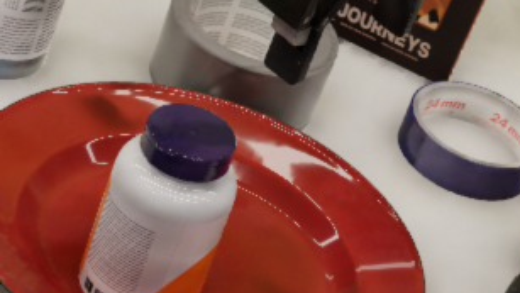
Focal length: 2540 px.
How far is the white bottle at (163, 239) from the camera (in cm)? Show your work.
True span ≈ 6.3 cm
Endpoints: (96, 215), (213, 257)
Span in pixels = sqrt((213 - 96)^2 + (257 - 215)^2) = 124 px
Distance from the camera = focal length * true span / span in pixels = 2540 * 6.3 / 124 = 129.0 cm
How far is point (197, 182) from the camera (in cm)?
127.1
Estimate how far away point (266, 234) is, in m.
1.420
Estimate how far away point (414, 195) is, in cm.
150.9
